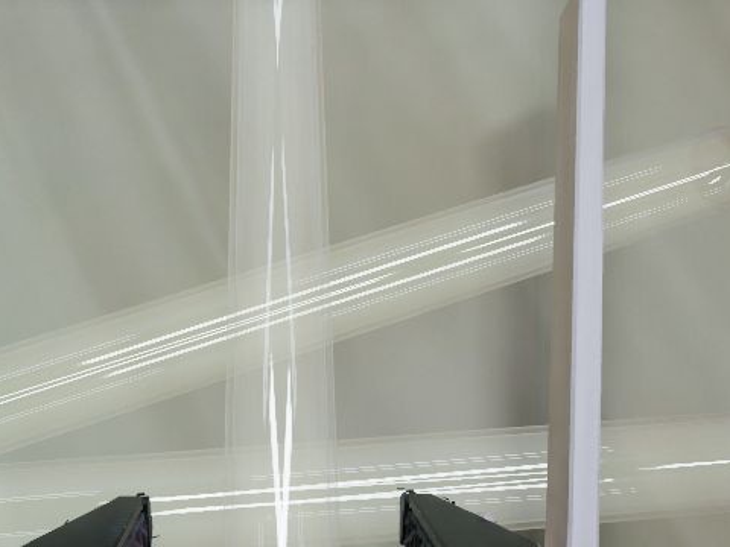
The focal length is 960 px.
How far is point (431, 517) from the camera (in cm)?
8.2
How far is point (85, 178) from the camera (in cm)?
16.2
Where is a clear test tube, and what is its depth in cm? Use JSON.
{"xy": [283, 432], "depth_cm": 11.7}
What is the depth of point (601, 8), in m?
0.136
